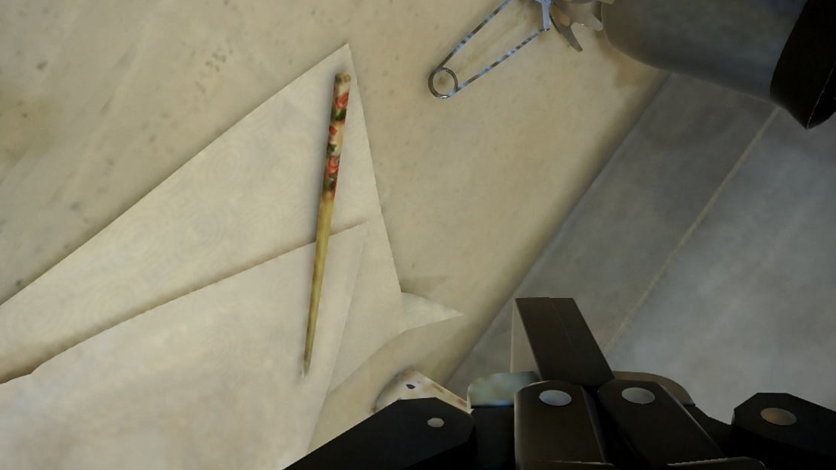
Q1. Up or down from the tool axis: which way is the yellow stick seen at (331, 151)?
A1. down

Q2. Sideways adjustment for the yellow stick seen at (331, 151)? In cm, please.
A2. 6.3 left

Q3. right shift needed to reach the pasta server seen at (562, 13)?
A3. yes

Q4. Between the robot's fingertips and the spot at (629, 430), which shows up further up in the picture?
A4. the robot's fingertips

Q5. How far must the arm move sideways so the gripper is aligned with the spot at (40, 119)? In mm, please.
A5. 167 left

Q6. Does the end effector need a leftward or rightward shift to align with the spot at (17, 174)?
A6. left

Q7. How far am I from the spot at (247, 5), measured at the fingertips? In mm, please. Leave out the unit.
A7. 264

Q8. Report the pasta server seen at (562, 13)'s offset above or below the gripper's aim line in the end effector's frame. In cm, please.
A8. 3.5 up

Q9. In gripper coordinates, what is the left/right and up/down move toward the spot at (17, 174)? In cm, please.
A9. 17.8 left, then 1.1 down

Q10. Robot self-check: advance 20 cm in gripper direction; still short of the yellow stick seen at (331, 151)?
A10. yes

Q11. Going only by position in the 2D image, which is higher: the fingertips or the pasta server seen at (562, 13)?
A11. the pasta server seen at (562, 13)

